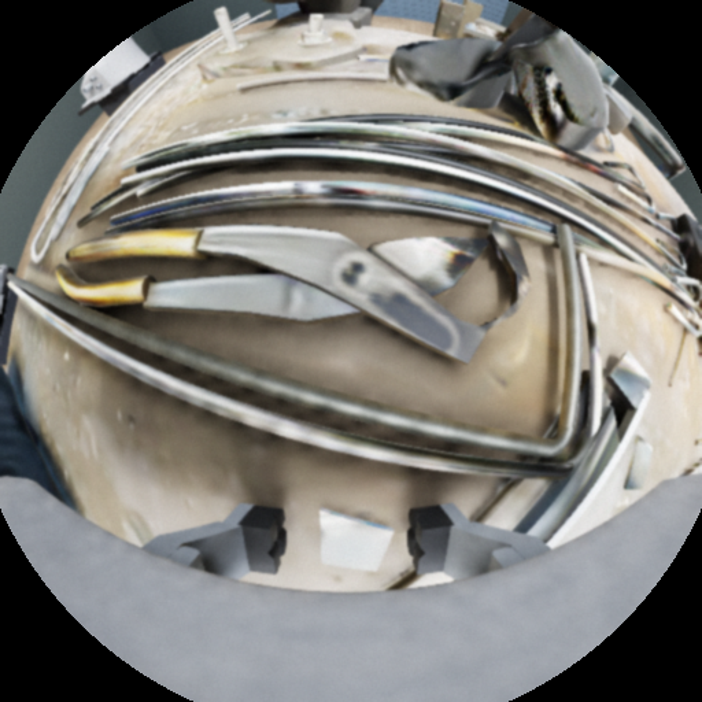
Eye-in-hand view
<question>Could you estimate how far the shiny metal rod at (355,204) is from the camera?</question>
<answer>From the viewpoint of this photo, the shiny metal rod at (355,204) is 8.7 centimetres away.</answer>
<question>Find the depth of pixel (490,598).</question>
<answer>The z-distance from the camera to pixel (490,598) is 2.2 centimetres.</answer>
<question>Which object has the greater depth, the yellow handled pliers at (343,268) or pixel (492,111)?</question>
<answer>Ranking the yellow handled pliers at (343,268) and pixel (492,111) by depth, the farther comes out as pixel (492,111).</answer>
<question>What is the depth value of pixel (235,501)?</question>
<answer>The camera is separated from pixel (235,501) by 8.1 centimetres.</answer>
<question>What depth would a depth sensor at the camera report for pixel (162,329)?</question>
<answer>The depth of pixel (162,329) is 8.8 centimetres.</answer>
<question>how far away is the yellow handled pliers at (343,268) from the shiny metal rod at (355,204)</question>
<answer>The shiny metal rod at (355,204) and the yellow handled pliers at (343,268) are 2.9 centimetres apart.</answer>
